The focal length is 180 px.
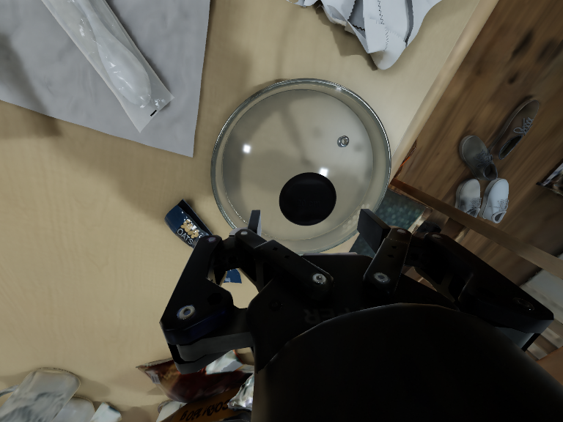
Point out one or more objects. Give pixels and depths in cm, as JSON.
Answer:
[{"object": "snack wrapper", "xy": [191, 231], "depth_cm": 25.5}, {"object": "chair", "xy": [403, 209], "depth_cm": 61.5}, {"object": "plastic wrapped packet", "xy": [105, 33], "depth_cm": 15.7}, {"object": "grey shoe", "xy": [470, 156], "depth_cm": 97.4}]

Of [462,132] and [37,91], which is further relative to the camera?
[462,132]

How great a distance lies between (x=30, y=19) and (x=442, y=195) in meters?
1.543

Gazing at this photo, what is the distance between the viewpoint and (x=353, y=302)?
0.072 metres

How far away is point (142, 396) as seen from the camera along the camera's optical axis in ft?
1.641

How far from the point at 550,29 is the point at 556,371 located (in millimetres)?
1318

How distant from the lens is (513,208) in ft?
3.871

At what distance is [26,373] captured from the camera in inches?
16.81

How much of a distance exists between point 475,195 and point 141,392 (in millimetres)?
1681

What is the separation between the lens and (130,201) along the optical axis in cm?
24.9

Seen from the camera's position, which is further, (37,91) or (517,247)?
(517,247)

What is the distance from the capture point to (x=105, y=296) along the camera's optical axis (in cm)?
32.6

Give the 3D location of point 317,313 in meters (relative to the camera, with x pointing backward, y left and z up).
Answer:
(-0.068, -0.013, -0.038)

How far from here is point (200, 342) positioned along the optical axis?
0.213ft

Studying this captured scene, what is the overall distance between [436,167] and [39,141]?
1431 mm

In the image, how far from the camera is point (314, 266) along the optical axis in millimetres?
81

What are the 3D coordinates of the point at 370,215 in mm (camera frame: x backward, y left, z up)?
(-145, -70, -3)

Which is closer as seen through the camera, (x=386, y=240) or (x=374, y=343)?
(x=374, y=343)
